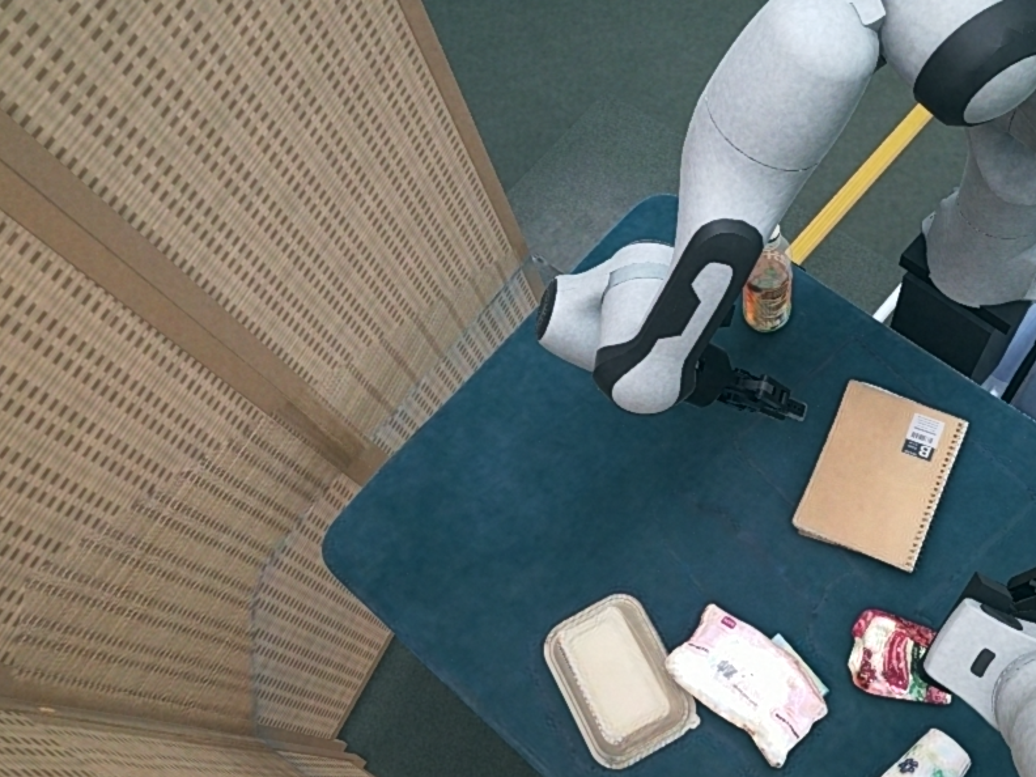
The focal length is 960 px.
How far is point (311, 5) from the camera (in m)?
1.06
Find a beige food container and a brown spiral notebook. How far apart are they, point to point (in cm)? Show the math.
Beige food container: pixel (599, 652), depth: about 111.6 cm
Brown spiral notebook: pixel (888, 442), depth: about 119.9 cm
Gap across the image: about 43.4 cm
Depth gap = 119.9 - 111.6 = 8.3 cm
Straight-line distance = sqrt(gap across the image^2 + depth gap^2) = sqrt(43.4^2 + 8.3^2) = 44.2 cm
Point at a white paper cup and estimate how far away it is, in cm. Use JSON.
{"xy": [933, 756], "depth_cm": 102.2}
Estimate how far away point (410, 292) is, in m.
1.48
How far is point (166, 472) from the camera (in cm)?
114.8
